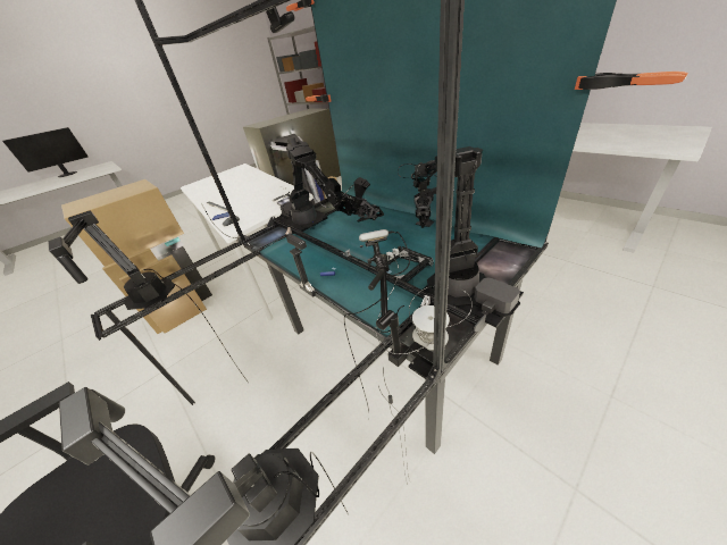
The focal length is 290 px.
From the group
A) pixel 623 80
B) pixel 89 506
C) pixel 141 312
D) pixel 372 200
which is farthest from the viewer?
pixel 372 200

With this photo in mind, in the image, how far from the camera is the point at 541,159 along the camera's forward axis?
3.285 feet

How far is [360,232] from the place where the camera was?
144.9 cm

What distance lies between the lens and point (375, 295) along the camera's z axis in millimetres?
1059

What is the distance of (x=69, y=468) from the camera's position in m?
0.962

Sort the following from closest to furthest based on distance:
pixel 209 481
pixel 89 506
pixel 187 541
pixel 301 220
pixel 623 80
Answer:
pixel 187 541, pixel 209 481, pixel 623 80, pixel 89 506, pixel 301 220

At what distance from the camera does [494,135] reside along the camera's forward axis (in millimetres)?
1078

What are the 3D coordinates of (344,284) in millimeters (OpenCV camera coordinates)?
(-74, 47, 1135)

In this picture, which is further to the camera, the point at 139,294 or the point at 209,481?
the point at 139,294

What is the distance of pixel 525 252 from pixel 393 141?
2.641ft

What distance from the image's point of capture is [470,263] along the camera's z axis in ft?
3.089

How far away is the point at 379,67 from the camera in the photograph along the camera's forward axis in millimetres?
1277

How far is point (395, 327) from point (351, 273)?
475 millimetres

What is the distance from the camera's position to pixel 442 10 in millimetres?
333

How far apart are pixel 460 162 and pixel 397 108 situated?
0.745 meters

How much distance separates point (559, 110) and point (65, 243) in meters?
1.608

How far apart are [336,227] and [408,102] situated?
0.661 m

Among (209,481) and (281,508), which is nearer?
(209,481)

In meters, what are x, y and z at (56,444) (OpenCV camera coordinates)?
(-1.050, 0.588, 0.987)

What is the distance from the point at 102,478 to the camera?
36.32 inches

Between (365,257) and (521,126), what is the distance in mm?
744

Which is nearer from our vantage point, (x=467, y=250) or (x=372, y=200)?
(x=467, y=250)

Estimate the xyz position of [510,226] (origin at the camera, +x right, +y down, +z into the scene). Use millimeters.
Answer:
(608, -190, 1194)
